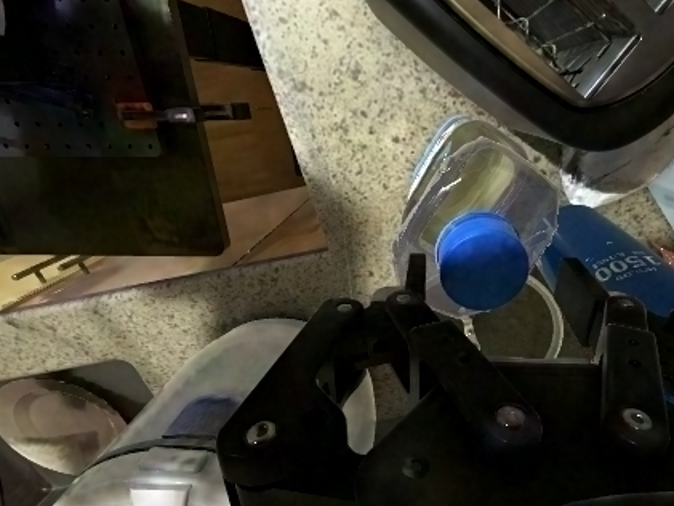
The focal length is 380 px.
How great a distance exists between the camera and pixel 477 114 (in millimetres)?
372

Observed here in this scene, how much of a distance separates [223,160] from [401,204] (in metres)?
1.036

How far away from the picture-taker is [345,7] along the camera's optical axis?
1.222 ft

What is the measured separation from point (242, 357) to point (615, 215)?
1.462 feet

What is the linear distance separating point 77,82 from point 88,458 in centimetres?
76.7

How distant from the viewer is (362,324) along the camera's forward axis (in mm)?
119

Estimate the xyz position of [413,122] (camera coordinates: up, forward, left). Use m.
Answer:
(0.139, 0.394, -0.092)

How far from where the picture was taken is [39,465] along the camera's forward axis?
0.996 m

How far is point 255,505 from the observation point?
7.9 centimetres

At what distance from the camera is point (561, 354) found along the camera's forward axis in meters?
0.454

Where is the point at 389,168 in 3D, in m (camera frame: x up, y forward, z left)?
(0.094, 0.420, -0.070)

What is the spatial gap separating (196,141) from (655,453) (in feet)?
1.839

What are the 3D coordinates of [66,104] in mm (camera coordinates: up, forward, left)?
(168, 530, 283)

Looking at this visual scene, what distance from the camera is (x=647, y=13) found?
162 mm

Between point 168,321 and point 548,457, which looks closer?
point 548,457

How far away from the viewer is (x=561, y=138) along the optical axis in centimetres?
20.2

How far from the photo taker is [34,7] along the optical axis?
51.2cm

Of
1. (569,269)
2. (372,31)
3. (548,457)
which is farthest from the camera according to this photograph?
(372,31)

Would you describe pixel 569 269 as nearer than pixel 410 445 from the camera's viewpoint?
No

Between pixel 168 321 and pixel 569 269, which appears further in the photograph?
pixel 168 321

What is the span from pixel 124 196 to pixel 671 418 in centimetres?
63.9

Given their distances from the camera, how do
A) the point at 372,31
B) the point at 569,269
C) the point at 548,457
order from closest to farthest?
the point at 548,457, the point at 569,269, the point at 372,31

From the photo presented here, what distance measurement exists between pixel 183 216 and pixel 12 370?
0.341 m
